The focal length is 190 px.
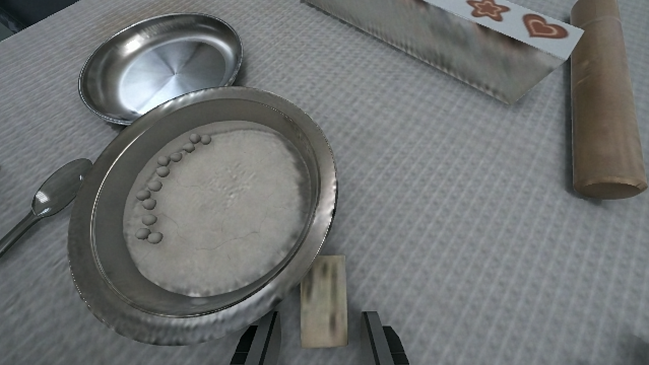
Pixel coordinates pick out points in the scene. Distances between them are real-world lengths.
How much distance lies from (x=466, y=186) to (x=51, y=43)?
42.9 cm

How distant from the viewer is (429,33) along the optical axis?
0.545ft

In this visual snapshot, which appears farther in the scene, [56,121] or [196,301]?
[56,121]

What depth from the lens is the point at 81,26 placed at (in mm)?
213

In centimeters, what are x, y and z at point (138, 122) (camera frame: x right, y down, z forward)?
(-11.3, -3.7, 11.6)

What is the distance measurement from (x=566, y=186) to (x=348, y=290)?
0.17 meters

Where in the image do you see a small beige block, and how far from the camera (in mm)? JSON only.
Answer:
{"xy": [321, 317], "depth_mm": 96}

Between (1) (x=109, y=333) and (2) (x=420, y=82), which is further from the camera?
(2) (x=420, y=82)

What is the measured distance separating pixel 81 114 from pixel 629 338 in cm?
41.7

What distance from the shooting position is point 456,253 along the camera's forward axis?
0.405 feet

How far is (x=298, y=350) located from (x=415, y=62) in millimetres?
249

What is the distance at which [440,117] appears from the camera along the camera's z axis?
0.533ft

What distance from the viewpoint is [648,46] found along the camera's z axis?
0.626 feet

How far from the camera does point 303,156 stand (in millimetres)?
128

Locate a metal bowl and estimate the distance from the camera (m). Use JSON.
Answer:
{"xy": [165, 324], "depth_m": 0.080}

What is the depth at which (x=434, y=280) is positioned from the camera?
118mm

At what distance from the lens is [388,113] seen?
0.540ft

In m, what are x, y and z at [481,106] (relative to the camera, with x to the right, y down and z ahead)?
(0.138, -0.066, 0.166)

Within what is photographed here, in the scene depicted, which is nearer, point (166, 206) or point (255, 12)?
point (166, 206)
